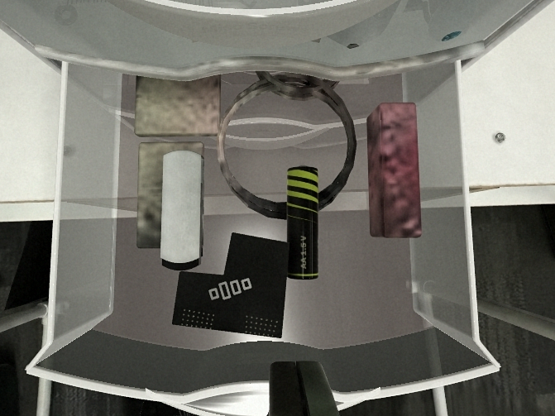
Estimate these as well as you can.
How far is it from the spot at pixel (x=315, y=69) over to the black l-shaped card @ (x=260, y=273)?
=> About 8.4 cm
distance from the usb flash drive @ (x=179, y=193) to the pink eraser @ (x=397, y=193)?
=> About 9.6 cm
Checking: how far is the spot at pixel (x=535, y=198) from the mottled rectangular block @ (x=174, y=113)?
=> About 59.4 cm
Between the spot at pixel (x=522, y=116) and the battery @ (x=307, y=261), how far is it?
=> About 20.4 cm
What's the camera's distance to the pink eraser @ (x=397, y=193)?
=> About 15.0 cm
I'm checking: the usb flash drive @ (x=179, y=193) further than 7 cm from the camera? Write 1 for yes and 0 for no.
=> 1
Range to the black l-shaped card @ (x=260, y=273)?
=> About 14.7 cm
